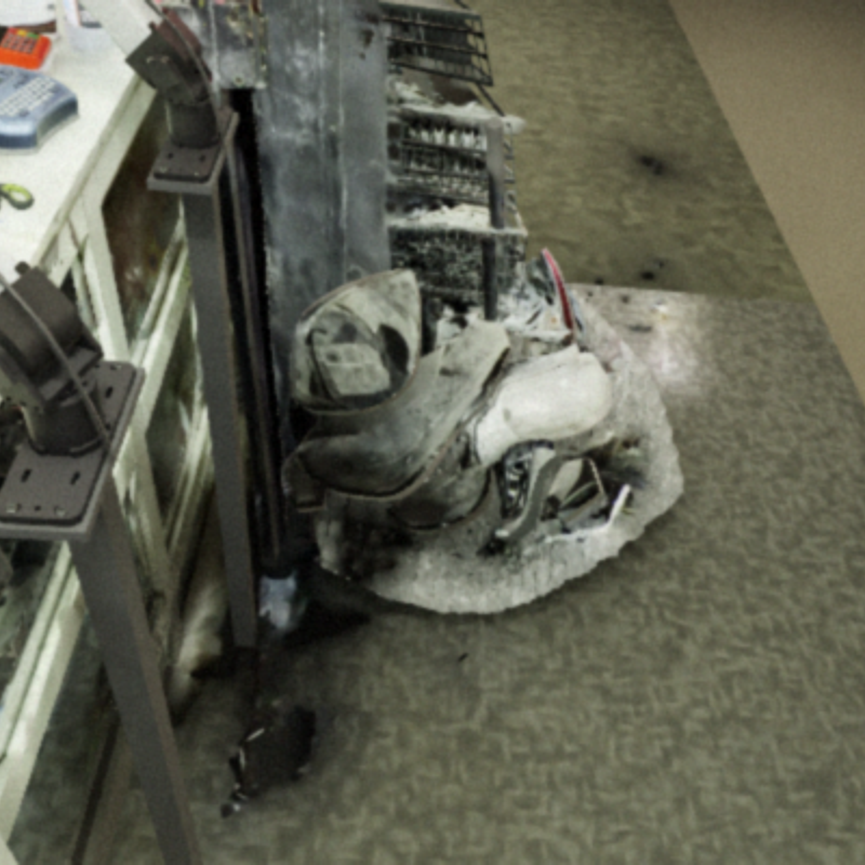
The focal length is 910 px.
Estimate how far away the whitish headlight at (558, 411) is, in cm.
211.9
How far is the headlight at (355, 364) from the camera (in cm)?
169.6
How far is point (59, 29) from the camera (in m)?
1.472
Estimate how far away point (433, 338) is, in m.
2.230
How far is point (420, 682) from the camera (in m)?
2.029
